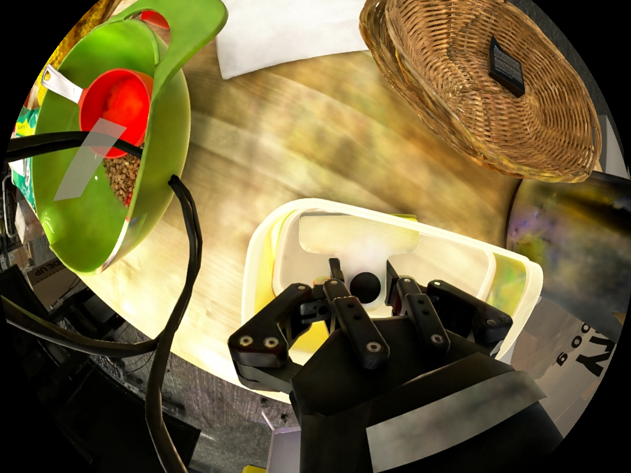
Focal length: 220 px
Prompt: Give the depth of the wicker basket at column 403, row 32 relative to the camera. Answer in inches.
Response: roughly 3.4 inches

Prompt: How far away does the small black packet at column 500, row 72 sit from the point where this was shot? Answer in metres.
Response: roughly 0.100 metres

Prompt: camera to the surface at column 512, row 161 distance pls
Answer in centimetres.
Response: roughly 9.0 centimetres

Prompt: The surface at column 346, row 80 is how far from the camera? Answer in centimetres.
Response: roughly 14.2 centimetres

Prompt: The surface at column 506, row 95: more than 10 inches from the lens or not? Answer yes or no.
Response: no

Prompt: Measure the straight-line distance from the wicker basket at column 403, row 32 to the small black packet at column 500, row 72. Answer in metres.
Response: roughly 0.102 metres

